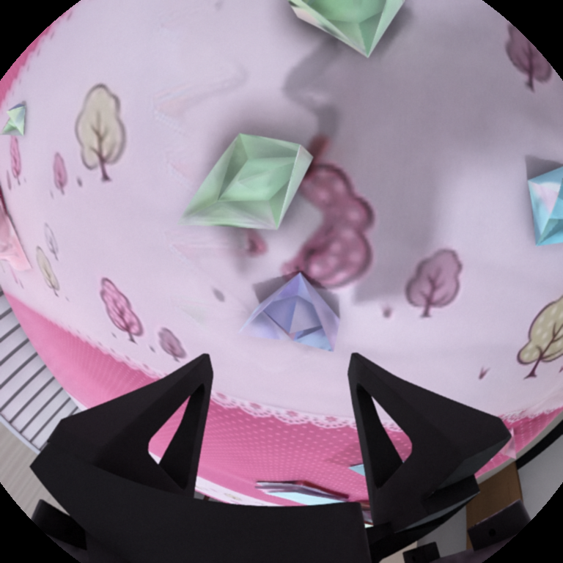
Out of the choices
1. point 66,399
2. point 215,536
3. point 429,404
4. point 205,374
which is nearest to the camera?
point 215,536

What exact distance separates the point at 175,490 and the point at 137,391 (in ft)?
0.127

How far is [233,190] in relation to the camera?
0.326 ft

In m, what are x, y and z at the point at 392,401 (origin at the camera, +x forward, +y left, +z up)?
(0.062, -0.034, -0.037)

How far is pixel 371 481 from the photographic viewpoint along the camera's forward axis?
0.066 m

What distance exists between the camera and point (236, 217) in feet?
0.379

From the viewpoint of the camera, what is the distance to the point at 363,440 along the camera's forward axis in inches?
3.12

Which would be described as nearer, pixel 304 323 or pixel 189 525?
pixel 189 525

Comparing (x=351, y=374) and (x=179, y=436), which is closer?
(x=179, y=436)

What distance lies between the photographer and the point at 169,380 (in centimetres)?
7.0

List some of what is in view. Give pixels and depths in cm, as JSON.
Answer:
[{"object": "green paper boat", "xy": [239, 196], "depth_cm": 11.0}, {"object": "lavender paper boat", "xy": [314, 324], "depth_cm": 13.3}]

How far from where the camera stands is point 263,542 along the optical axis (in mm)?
20

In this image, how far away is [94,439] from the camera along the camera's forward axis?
0.105 ft

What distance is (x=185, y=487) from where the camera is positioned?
2.42 inches

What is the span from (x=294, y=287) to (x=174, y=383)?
8.6cm

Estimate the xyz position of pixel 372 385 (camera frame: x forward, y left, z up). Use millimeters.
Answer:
(77, -33, -38)

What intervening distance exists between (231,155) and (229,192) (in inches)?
0.88
